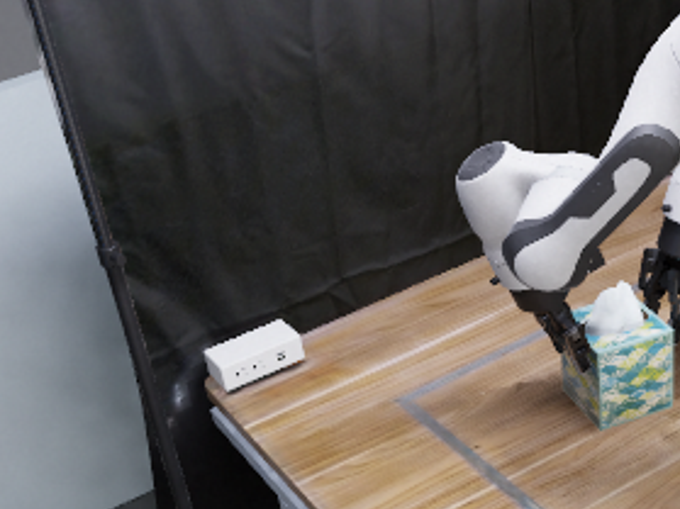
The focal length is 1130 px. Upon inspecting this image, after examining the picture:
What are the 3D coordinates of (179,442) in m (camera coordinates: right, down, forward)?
(-0.265, 0.310, 1.846)

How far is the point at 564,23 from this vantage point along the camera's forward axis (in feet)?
6.349

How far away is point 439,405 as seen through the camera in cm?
164.8

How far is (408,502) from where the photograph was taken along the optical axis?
1.468 meters

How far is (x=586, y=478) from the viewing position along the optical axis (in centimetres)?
146.0

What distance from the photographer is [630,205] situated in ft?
3.912

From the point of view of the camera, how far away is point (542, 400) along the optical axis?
162.1 centimetres

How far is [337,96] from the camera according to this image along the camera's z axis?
5.753 feet

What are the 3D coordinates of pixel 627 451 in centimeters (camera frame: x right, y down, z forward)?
(38.1, 26.2, 149.5)

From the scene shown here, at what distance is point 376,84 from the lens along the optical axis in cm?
178.4
